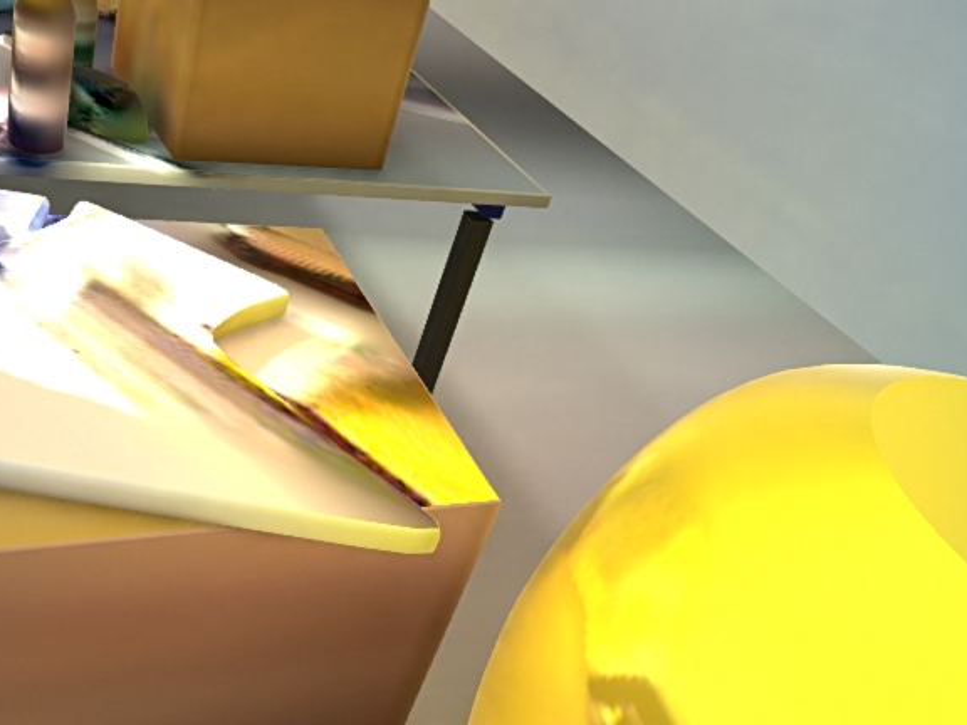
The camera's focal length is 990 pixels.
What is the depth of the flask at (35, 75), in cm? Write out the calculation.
Real size: about 6.1 cm
Edges: (10, 74), (70, 78)
Size in the image = sqrt((70 - 10)^2 + (78 - 74)^2) = 60 px
Depth = focal length * real size / size in the image = 990 * 6.1 / 60 = 100.7 cm
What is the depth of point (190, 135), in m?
1.16
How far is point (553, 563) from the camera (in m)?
0.98
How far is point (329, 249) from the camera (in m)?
1.17
